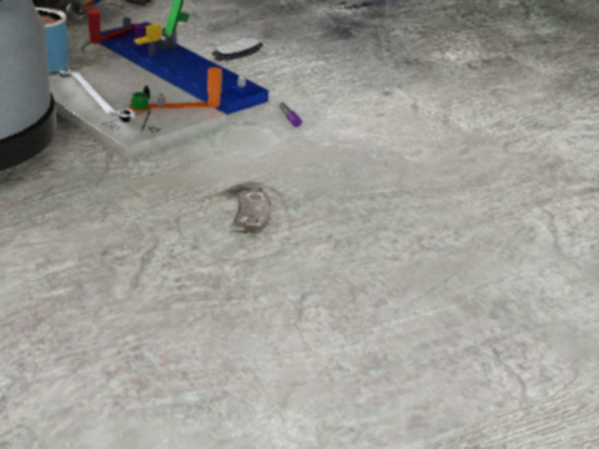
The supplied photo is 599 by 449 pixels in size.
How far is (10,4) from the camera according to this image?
126.3 cm

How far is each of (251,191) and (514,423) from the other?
1.775 ft

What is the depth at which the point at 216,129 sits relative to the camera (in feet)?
5.109

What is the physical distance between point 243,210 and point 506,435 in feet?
1.672

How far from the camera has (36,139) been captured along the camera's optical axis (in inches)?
51.74

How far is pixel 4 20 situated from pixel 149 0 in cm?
87.6

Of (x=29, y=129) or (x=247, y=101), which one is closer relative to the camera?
(x=29, y=129)

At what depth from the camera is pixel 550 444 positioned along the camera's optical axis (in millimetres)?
984

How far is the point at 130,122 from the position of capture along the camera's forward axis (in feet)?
4.952

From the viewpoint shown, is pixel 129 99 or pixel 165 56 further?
pixel 165 56

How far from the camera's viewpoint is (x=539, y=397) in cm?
104.7

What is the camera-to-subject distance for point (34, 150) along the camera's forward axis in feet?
4.317

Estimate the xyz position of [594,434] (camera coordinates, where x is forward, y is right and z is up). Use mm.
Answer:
(1002, 317, -226)

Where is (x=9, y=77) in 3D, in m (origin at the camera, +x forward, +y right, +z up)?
(1.234, -0.383, 0.194)

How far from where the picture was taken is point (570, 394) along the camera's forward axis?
1054mm

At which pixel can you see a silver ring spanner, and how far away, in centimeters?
[127,117], 148.4 centimeters

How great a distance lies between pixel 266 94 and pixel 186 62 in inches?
7.26

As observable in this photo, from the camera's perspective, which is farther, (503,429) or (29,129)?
(29,129)
